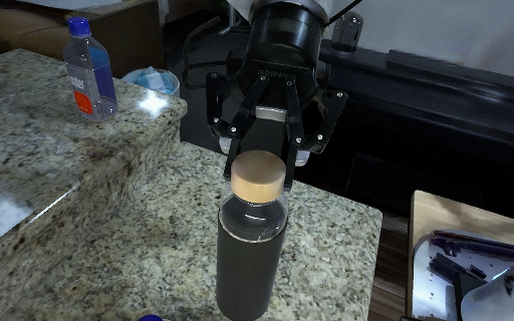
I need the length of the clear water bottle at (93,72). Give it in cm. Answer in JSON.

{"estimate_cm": 15.1}

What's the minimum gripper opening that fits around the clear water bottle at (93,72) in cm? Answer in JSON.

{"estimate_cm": 7.3}

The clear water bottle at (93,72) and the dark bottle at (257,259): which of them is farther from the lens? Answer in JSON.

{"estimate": "clear water bottle"}

